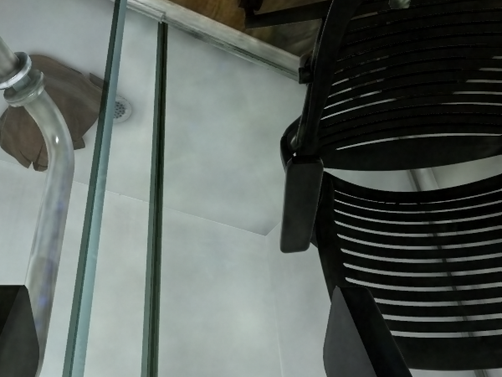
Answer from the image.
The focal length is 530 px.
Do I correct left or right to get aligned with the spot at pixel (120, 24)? Left.
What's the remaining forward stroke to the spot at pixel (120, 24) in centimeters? 26.6 cm.
